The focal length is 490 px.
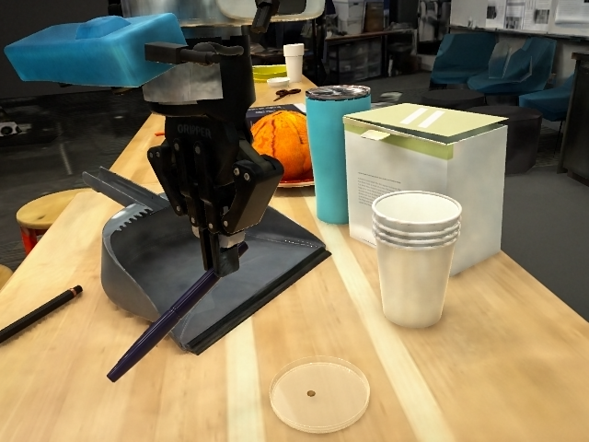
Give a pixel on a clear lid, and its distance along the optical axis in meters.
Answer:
[351, 401], 0.376 meters

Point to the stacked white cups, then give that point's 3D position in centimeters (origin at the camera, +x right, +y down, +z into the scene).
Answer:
[424, 219], at (12.6, -0.1, 47.7)

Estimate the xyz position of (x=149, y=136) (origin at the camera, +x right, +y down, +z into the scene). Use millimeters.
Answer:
(-374, -218, 1269)

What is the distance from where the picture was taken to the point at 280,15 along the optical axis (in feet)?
0.98

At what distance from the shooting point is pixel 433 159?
49.4 centimetres

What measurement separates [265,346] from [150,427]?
0.12 meters

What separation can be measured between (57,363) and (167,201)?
226mm

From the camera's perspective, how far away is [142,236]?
24.93 inches

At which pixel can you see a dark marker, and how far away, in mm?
(205, 285), 374 mm

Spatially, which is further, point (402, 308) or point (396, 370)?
point (402, 308)

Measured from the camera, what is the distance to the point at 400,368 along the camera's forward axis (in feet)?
1.34

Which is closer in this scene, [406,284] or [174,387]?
[174,387]

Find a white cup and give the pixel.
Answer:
(293, 74)

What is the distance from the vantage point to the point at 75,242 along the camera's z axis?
684 mm

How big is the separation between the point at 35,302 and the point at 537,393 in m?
0.50

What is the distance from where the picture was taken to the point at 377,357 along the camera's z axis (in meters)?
0.42

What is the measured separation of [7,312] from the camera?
526mm

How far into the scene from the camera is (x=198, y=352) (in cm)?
44.2

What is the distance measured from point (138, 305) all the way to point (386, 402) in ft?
0.84

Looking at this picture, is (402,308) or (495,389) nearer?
(495,389)

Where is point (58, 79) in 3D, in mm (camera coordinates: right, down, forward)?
(-132, -79, 274)
